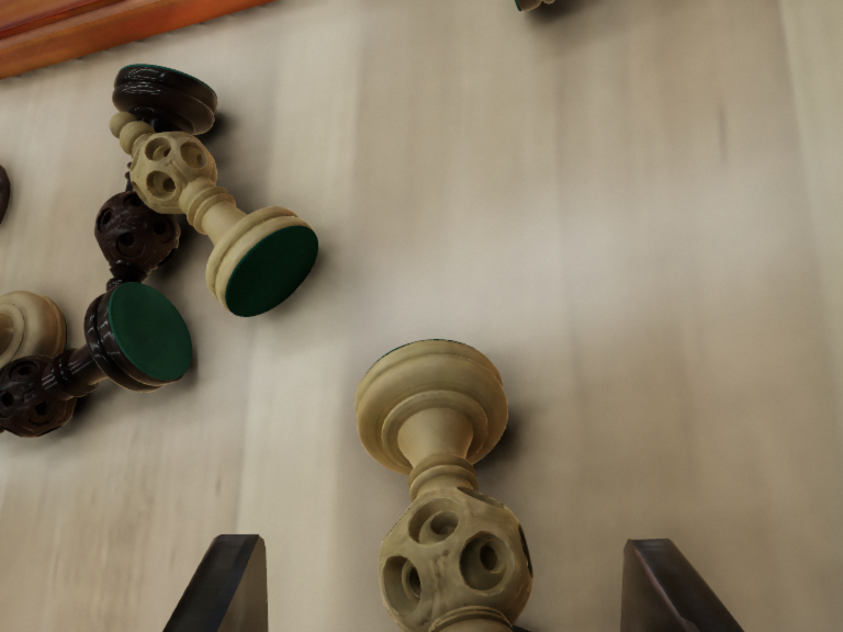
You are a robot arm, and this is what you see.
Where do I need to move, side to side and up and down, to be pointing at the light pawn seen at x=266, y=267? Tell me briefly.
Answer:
About 1.6 inches to the left and 1.5 inches up.
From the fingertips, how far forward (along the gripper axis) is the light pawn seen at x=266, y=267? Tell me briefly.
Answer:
3.0 inches in the pointing direction.
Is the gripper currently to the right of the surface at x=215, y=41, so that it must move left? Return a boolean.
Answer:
true
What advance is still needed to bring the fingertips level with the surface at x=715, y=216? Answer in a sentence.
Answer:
That'd be 2.3 inches.
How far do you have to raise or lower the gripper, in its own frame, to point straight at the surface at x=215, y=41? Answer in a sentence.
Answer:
The up/down offset of the surface at x=215, y=41 from the tool axis, in the gripper frame, is 4.0 inches up.
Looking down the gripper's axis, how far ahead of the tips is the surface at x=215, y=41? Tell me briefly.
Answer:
Approx. 5.7 inches.
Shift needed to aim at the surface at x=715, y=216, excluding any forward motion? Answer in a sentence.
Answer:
Translate 2.3 inches to the right and 2.0 inches up.
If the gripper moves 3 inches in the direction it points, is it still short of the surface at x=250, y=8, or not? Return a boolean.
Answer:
true
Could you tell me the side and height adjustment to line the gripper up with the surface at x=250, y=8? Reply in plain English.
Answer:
2.2 inches to the left and 4.3 inches up in the gripper's own frame.
